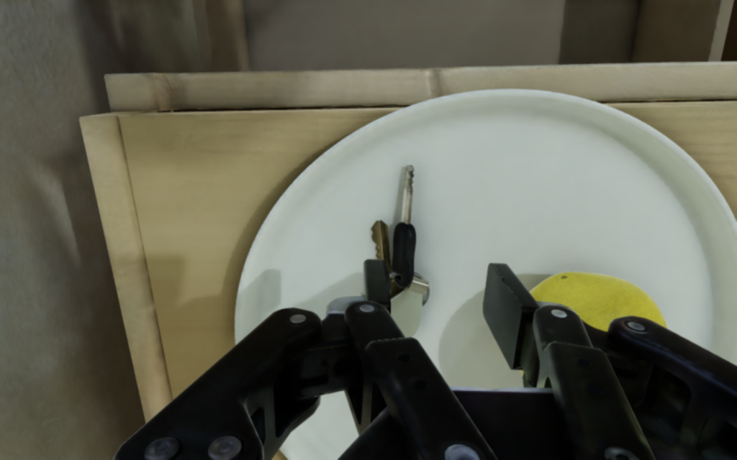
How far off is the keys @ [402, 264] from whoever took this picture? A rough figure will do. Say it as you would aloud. Nine inches.
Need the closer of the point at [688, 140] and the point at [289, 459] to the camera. The point at [688, 140].
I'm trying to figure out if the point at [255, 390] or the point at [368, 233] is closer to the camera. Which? The point at [255, 390].
